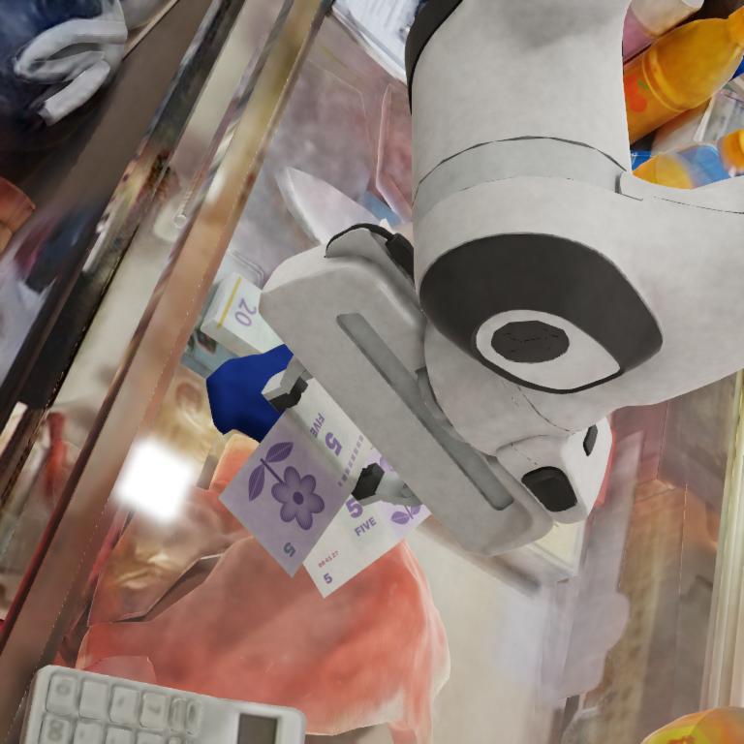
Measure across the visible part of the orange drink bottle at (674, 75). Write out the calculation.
Physical span ≈ 6.5 cm
Edge pixels: (654, 41), (693, 108)
Span in pixels = √((693 − 654)² + (108 − 41)²) = 78 px
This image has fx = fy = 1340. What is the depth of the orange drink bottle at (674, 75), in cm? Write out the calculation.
Distance = focal length × physical span ÷ span in pixels = 1340 × 6.5 ÷ 78 = 111.7 cm
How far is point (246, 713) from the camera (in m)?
0.789
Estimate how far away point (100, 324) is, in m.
1.094
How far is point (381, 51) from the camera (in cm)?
110.1
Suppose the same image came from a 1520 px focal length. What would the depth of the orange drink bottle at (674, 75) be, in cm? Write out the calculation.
Distance = focal length × physical span ÷ span in pixels = 1520 × 6.5 ÷ 78 = 126.7 cm
